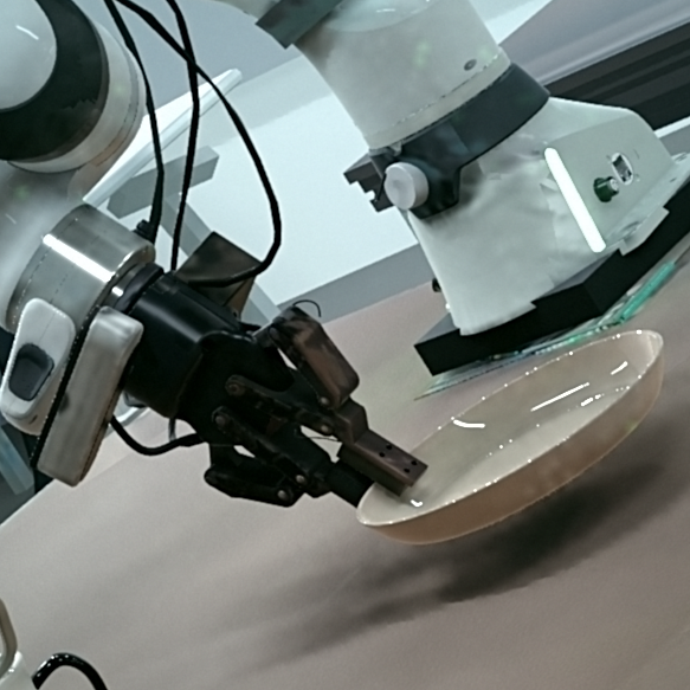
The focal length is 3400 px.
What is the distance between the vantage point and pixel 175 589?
7.380ft

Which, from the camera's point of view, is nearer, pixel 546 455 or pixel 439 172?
pixel 546 455

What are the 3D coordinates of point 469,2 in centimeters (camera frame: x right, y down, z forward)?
(8.3, -22.9, 227.8)

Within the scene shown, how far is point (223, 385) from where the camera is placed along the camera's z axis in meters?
1.95

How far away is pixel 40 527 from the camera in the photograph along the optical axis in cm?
270.1

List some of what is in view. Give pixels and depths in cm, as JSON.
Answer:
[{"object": "plate", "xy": [549, 442], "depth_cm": 189.8}]

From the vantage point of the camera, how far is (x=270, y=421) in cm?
194.3

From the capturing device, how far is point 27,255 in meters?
1.94

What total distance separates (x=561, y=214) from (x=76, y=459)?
47.6cm

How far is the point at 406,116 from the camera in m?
2.25

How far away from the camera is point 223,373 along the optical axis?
6.369 ft

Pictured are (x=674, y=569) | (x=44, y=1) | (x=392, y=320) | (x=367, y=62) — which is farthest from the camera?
(x=392, y=320)

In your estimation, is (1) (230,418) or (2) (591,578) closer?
(2) (591,578)

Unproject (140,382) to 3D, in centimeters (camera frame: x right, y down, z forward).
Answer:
(-11.7, 2.2, 193.8)

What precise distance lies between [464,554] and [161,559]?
47.0cm

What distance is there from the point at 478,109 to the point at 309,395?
38.1 centimetres

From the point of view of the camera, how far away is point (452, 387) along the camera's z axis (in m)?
2.32

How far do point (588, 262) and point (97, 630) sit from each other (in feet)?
1.34
